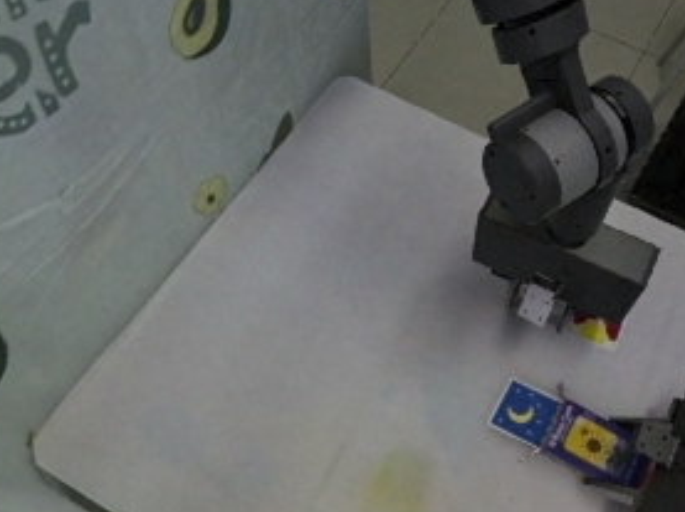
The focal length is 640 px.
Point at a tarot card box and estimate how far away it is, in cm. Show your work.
Location: (609, 461)
Endpoints: (554, 420), (645, 475)
Apparent size = √((645 − 554)² + (475 − 420)²) = 106 px
Real size ≈ 10.1 cm
Depth = focal length × real size ÷ apparent size = 640 × 10.1 ÷ 106 = 61.0 cm
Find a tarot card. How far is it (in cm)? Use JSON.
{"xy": [527, 419], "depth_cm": 66.4}
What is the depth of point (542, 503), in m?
0.64
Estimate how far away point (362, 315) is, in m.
0.71
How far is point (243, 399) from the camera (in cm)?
66.9
